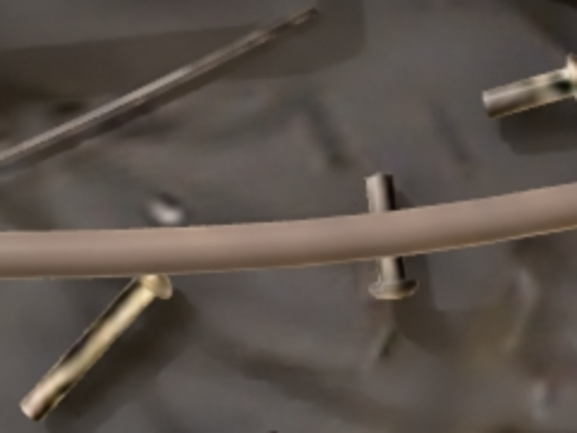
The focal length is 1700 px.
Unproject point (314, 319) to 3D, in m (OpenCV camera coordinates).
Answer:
(0.003, 0.012, 0.201)

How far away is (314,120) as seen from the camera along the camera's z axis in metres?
0.199

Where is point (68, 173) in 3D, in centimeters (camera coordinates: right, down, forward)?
(-2.6, -0.5, 20.1)

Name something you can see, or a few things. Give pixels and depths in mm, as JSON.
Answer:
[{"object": "brass screw", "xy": [99, 340], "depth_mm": 197}]

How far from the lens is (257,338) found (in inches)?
7.93

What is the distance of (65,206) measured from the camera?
0.201 metres

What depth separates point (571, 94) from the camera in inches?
7.56

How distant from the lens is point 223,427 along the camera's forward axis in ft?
0.664

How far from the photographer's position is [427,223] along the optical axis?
114 millimetres

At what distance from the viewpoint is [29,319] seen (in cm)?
20.3

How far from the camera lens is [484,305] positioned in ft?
0.655
